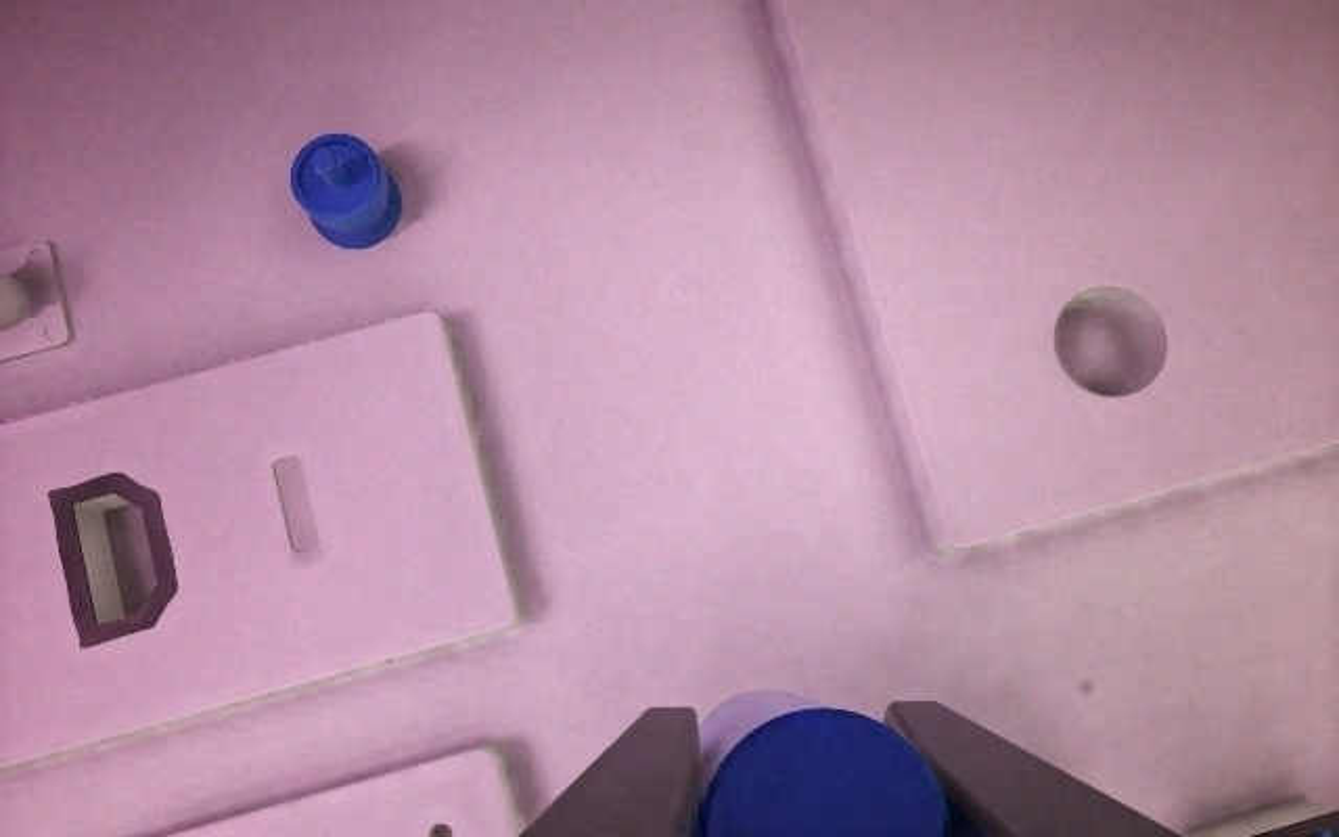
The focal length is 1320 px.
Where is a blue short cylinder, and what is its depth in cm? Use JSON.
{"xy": [362, 220], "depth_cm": 20.1}
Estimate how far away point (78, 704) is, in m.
0.191
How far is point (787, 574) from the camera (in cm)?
20.4
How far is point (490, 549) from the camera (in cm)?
19.5
